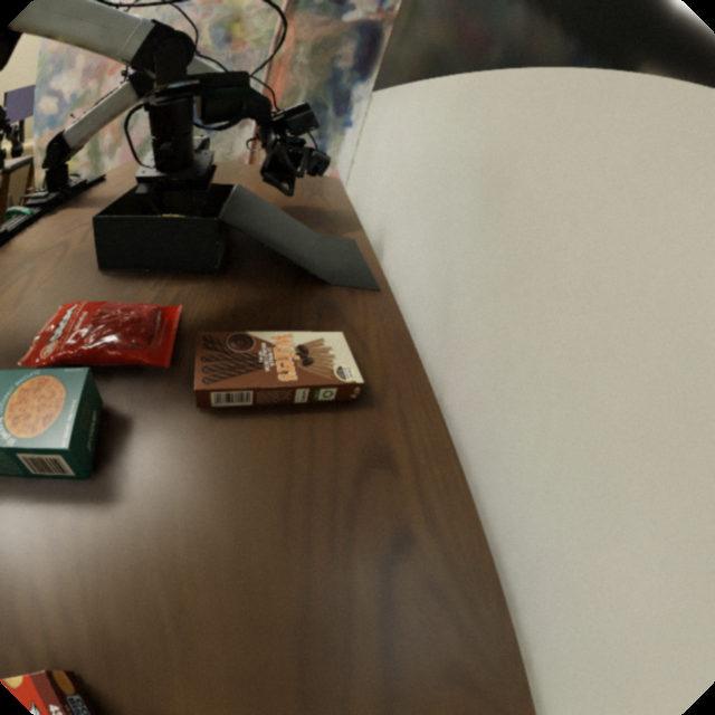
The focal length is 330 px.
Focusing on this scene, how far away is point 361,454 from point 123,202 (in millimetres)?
502

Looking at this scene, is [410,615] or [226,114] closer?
[410,615]

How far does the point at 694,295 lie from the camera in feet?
0.44

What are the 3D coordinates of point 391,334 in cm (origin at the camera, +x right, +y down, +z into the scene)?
(4.2, -2.9, 41.2)

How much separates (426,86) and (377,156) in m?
0.36

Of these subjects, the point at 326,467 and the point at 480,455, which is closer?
the point at 326,467

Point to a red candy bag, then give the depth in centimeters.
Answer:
(132, 343), 25.2 centimeters

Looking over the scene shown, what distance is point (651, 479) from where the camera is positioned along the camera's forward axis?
0.501 feet

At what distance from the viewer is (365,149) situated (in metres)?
1.08

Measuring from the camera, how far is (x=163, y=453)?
0.710 ft

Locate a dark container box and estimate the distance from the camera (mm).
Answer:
(235,206), 421 mm

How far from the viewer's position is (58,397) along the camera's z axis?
0.17 meters

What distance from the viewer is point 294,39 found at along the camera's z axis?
86.9cm

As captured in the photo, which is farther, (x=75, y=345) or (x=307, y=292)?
(x=307, y=292)

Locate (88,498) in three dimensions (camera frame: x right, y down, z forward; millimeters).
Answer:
(-190, 100, 166)

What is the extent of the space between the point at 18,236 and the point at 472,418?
33.56 inches

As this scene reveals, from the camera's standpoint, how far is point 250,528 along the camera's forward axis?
196 mm

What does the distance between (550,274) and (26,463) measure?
0.46m

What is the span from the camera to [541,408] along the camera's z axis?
274 millimetres
